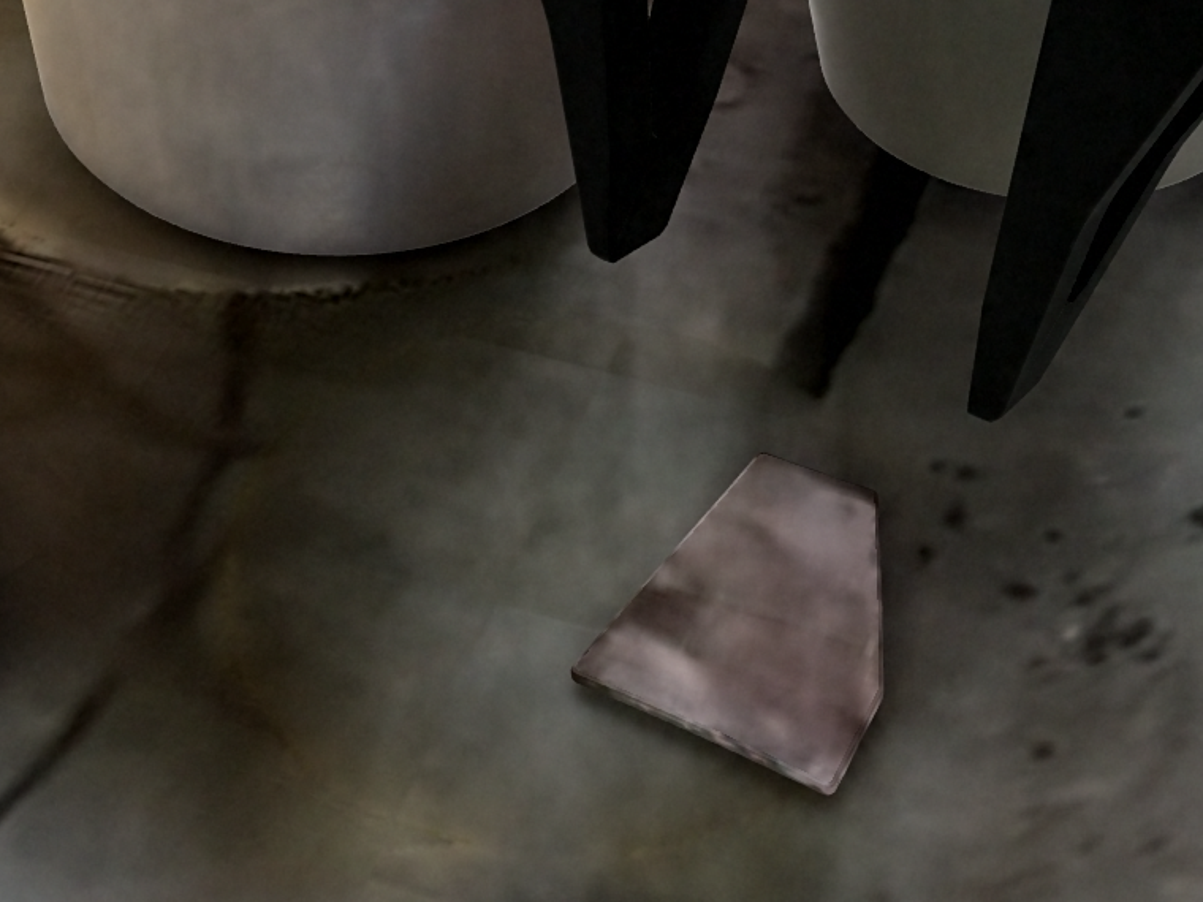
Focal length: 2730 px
**The pink shard at 681,652 — how wide is it in reality in centimeters? A rough figure will do.**
3 centimetres

**Range to the pink shard at 681,652?
a) 20 centimetres
b) 34 centimetres**
b)

